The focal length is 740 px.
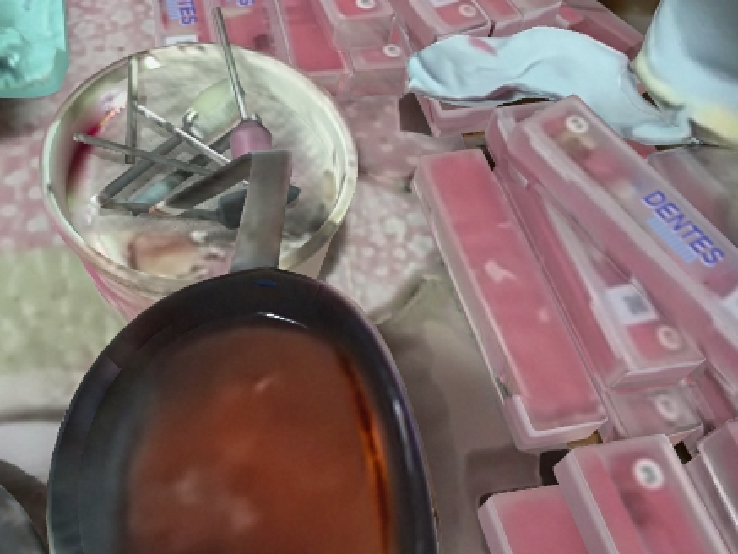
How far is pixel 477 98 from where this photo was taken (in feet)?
0.770

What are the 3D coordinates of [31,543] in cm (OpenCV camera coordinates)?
(-6.7, 5.2, 14.9)

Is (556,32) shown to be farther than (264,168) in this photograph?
Yes

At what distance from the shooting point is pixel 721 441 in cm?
17.4

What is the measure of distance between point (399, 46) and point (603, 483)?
0.523ft

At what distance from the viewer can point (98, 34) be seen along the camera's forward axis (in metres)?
0.263

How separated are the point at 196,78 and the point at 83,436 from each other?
0.439 feet

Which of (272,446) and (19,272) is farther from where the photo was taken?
(19,272)

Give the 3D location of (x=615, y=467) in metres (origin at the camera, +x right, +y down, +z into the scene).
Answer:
(0.055, 0.042, 0.177)

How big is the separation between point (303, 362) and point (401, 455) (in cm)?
2.0

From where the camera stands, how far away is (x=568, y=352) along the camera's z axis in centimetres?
20.6

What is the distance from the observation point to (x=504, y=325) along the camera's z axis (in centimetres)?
20.8

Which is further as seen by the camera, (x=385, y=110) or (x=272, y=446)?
(x=385, y=110)

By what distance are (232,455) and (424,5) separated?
0.193 m

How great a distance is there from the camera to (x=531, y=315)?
0.691 feet

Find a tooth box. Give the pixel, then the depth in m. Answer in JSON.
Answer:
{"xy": [735, 340], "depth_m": 0.184}

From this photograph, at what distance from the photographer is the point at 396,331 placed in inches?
8.56

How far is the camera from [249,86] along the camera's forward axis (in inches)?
8.34
